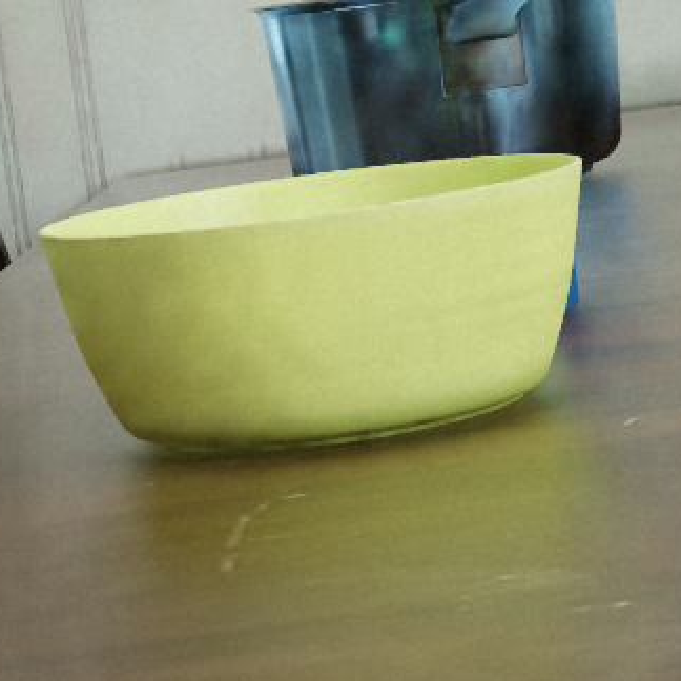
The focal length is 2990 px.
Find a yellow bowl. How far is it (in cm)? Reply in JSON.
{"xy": [452, 310], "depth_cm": 60.8}
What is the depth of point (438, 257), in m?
0.602
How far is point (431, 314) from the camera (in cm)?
60.6
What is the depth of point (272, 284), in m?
0.599
